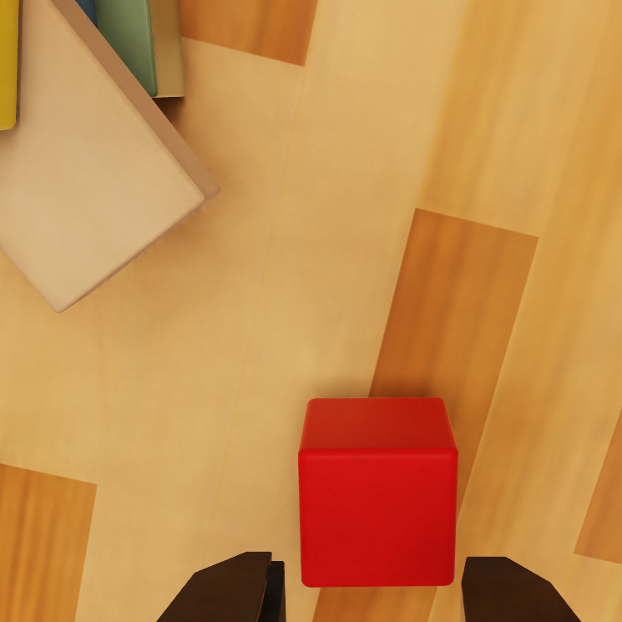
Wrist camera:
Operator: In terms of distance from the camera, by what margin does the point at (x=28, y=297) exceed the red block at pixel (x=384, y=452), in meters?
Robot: 0.048 m.
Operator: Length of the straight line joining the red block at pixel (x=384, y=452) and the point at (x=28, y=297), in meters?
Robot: 0.097 m.
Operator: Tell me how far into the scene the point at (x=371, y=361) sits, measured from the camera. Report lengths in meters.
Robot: 0.211 m.
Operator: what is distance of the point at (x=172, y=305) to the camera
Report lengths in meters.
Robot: 0.212 m.
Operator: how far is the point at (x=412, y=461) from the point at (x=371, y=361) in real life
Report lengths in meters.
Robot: 0.050 m.
